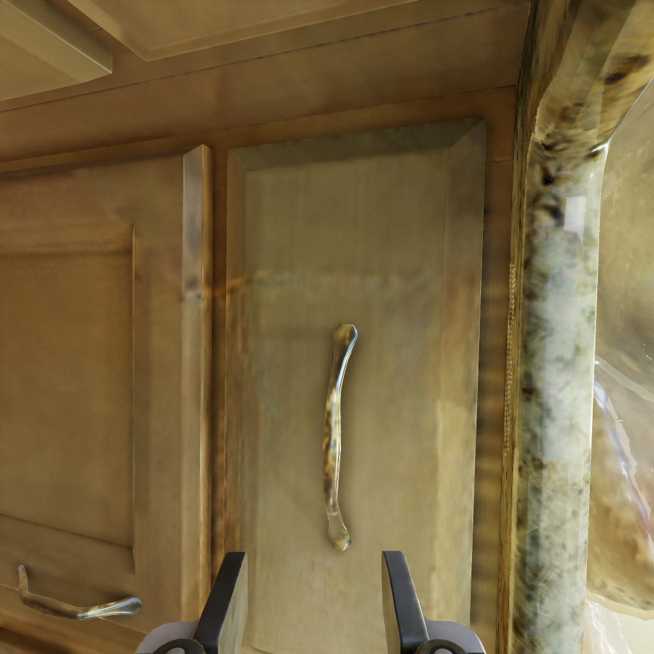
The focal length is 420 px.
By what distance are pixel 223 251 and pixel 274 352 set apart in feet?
0.267

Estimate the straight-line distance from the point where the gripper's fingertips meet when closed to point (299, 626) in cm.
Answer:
15.1

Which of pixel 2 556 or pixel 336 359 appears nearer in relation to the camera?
pixel 336 359

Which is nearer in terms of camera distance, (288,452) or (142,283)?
(288,452)

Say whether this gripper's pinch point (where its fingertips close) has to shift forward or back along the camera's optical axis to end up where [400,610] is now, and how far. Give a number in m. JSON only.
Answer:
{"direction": "back", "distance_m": 0.030}

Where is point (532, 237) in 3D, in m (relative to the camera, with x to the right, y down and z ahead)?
(0.093, -0.041, 0.189)

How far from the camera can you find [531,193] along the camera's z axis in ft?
0.621

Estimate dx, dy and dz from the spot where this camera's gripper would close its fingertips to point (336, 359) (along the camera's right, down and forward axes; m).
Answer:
(0.009, -0.063, 0.091)

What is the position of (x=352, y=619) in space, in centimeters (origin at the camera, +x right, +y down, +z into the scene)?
(1.5, 16.6, 23.6)

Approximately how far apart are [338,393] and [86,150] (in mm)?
270

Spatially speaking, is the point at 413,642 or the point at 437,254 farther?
the point at 437,254

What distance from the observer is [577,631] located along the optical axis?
18.5 cm

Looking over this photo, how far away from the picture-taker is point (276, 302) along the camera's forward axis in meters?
0.246

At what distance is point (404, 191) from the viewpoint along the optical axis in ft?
0.721

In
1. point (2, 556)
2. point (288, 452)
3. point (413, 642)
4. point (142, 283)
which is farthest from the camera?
point (2, 556)

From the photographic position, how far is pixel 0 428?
33.9cm

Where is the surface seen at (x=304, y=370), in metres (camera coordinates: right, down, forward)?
(-0.013, 0.025, 0.242)

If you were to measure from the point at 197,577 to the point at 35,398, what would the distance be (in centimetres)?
18.6

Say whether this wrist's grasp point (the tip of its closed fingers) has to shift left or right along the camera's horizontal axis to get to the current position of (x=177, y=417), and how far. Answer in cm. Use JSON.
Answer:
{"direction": "left", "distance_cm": 9.2}

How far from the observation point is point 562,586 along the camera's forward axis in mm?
184

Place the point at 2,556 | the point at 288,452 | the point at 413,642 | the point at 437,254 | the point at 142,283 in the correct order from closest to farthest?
the point at 413,642, the point at 437,254, the point at 288,452, the point at 142,283, the point at 2,556

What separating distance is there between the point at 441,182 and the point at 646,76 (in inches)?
3.95

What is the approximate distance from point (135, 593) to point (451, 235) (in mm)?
309

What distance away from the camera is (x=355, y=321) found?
0.757 ft

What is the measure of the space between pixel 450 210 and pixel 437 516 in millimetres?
159

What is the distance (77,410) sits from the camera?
31.0cm

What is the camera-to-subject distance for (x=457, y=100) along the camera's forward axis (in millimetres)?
226
